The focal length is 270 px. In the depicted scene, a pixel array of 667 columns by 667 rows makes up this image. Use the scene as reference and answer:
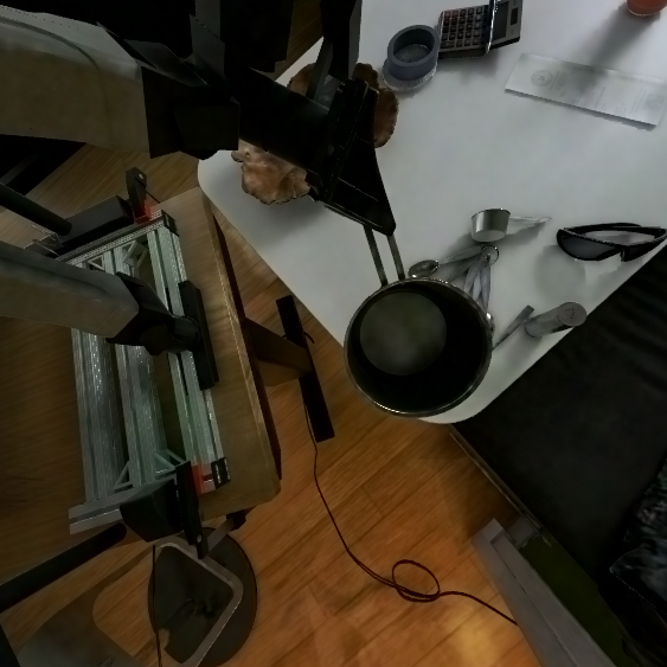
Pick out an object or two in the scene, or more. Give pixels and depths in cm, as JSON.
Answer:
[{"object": "till receipt", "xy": [616, 97], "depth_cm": 46.5}, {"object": "silver utensil", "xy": [483, 226], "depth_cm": 41.8}, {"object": "measuring spoons", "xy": [478, 276], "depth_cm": 44.5}, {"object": "calculator", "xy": [470, 23], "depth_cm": 52.3}, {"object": "steel pot", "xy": [433, 350], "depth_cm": 41.8}, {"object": "sunglasses", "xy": [569, 239], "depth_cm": 41.3}]

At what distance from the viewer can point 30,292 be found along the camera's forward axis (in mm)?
236

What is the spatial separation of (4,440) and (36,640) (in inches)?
21.74

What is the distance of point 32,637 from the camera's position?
0.639 m

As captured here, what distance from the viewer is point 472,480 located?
1.000 m

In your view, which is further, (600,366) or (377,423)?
(377,423)

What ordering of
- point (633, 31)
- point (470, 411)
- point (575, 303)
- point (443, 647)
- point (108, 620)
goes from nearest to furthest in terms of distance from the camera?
point (575, 303) < point (470, 411) < point (633, 31) < point (443, 647) < point (108, 620)

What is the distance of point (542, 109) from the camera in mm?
485

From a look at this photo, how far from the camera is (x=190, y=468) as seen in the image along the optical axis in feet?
1.272

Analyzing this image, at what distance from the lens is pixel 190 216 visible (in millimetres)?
551

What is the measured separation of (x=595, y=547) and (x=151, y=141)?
36.32 inches

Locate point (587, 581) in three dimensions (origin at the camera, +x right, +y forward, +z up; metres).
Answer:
(0.623, 0.659, -0.609)

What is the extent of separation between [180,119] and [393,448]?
1120 mm

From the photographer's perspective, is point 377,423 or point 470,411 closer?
point 470,411

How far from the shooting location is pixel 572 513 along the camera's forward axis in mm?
542

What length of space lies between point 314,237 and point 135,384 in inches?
15.89

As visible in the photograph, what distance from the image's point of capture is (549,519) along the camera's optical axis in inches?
21.70

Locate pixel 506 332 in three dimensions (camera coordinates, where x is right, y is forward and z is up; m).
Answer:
(0.266, 0.419, 0.001)
